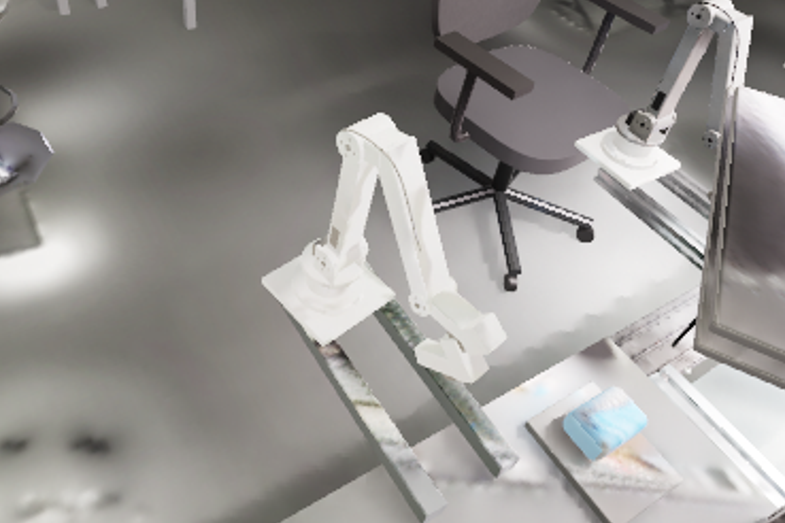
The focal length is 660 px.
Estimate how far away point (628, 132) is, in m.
1.124
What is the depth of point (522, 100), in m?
1.840
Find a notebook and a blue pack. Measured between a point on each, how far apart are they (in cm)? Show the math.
Notebook: at (611, 490), depth ≈ 77.4 cm
Blue pack: at (618, 411), depth ≈ 80.3 cm
Offset in the image plane ≈ 8.6 cm
Depth offset = 80.3 - 77.4 = 2.9 cm
Distance = √(offset in the image plane² + depth offset²) = √(8.6² + 2.9²) = 9.1 cm
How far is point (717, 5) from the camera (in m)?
0.956
